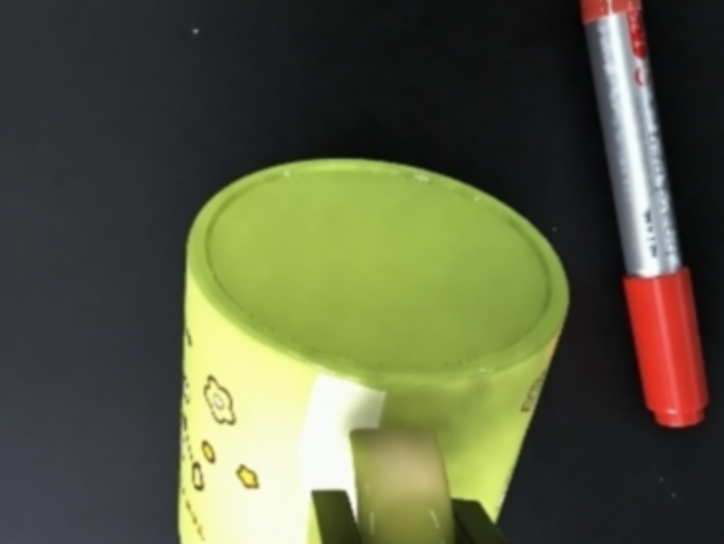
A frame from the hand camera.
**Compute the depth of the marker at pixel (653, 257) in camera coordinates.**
27.5 centimeters

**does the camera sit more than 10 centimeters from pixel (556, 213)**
yes

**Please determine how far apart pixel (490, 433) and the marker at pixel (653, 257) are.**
12.2 centimeters

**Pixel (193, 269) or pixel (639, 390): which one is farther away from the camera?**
pixel (639, 390)

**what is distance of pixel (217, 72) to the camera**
26.7 centimeters

